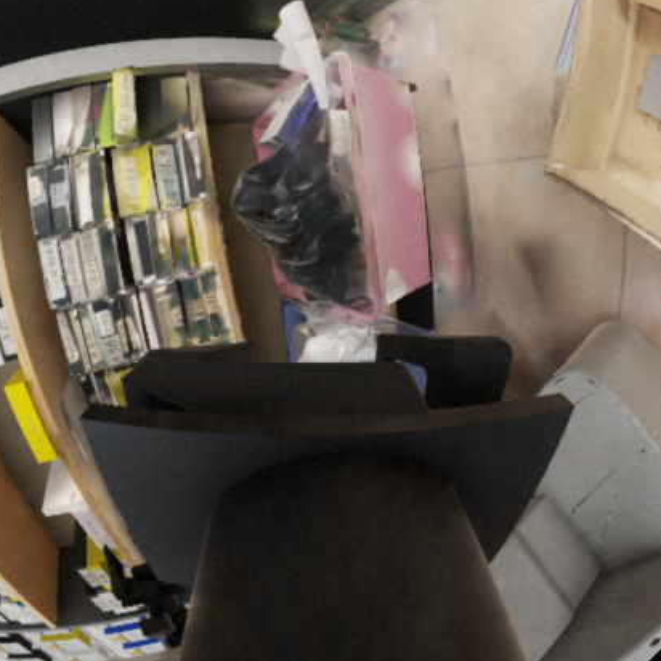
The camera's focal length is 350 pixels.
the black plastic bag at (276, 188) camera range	42.0 centimeters
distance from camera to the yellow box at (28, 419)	35.6 centimeters
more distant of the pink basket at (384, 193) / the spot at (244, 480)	the pink basket at (384, 193)
